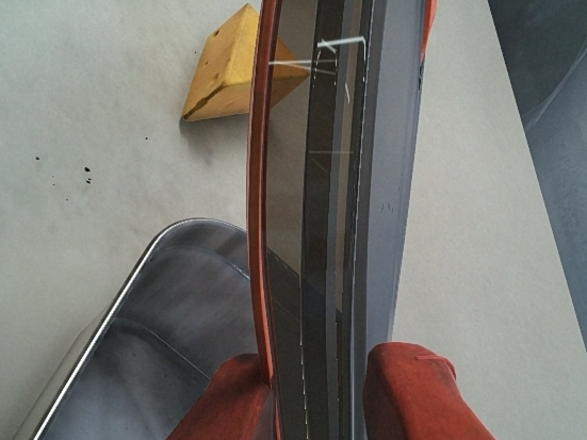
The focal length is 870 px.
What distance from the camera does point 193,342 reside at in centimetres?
34.0

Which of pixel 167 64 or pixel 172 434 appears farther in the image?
pixel 167 64

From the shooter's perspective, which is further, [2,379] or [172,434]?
[2,379]

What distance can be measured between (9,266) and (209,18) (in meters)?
0.215

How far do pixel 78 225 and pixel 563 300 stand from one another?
0.391 m

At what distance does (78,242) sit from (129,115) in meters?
0.079

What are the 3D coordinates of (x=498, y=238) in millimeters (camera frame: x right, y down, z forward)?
(139, 12, 592)

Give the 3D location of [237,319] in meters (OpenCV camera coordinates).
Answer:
(-0.021, 0.037, 0.330)

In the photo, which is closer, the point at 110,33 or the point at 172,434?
the point at 172,434

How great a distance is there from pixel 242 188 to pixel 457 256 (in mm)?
176

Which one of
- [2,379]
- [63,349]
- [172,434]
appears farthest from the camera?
[63,349]

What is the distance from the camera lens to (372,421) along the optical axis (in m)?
0.111

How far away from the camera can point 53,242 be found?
0.332 meters

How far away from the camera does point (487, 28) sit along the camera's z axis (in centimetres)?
77.5

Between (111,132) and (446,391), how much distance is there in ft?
0.994

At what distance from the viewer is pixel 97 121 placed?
37.9 cm

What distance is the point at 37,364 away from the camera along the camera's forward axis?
0.990ft

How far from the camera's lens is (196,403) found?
0.339 ft

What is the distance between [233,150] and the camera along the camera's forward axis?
1.430 ft

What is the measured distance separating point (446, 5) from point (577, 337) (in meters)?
0.299

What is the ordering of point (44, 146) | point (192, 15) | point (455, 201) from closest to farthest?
1. point (44, 146)
2. point (192, 15)
3. point (455, 201)

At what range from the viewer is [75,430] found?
29.7 centimetres

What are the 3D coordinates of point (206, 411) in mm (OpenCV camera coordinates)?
(-10, 22, 101)
